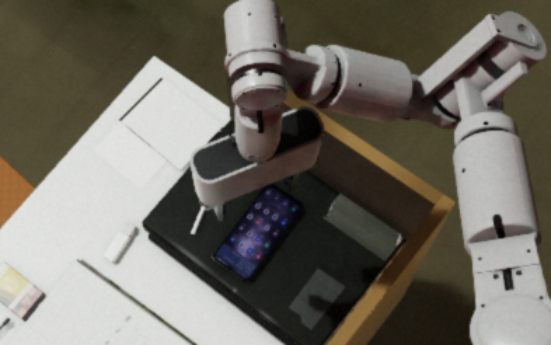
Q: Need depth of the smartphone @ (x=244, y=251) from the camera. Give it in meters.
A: 1.51
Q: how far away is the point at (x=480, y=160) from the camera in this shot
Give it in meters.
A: 0.98
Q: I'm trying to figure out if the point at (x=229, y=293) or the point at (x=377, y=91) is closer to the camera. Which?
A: point at (x=377, y=91)
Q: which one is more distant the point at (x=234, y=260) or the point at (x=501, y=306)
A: point at (x=234, y=260)
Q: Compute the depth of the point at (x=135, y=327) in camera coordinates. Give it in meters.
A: 1.49
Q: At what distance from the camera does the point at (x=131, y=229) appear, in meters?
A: 1.56
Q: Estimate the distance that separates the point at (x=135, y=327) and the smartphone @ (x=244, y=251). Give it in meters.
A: 0.22
